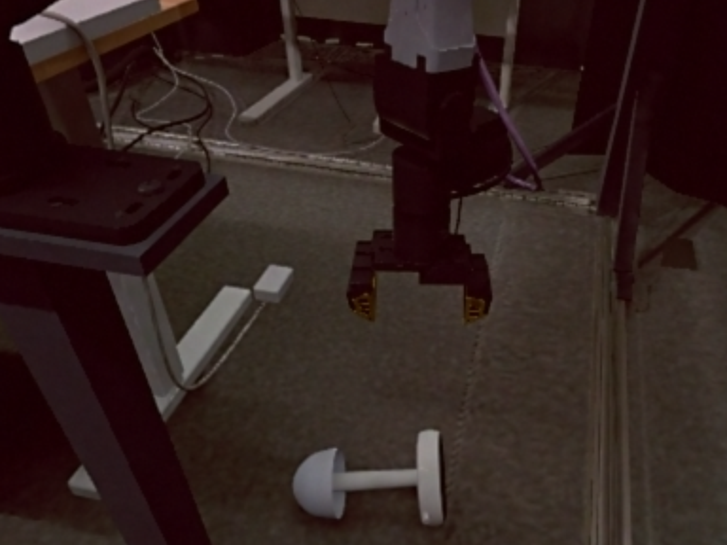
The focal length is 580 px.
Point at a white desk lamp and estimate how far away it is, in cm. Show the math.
Location: (315, 496)
Edge pixels: (293, 477), (444, 477)
Size in pixels = 444 − 293 = 151 px
Real size ≈ 20.2 cm
Depth = focal length × real size / size in pixels = 580 × 20.2 / 151 = 77.6 cm
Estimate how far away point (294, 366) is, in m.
1.008
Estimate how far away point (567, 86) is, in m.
2.196
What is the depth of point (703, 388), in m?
1.004
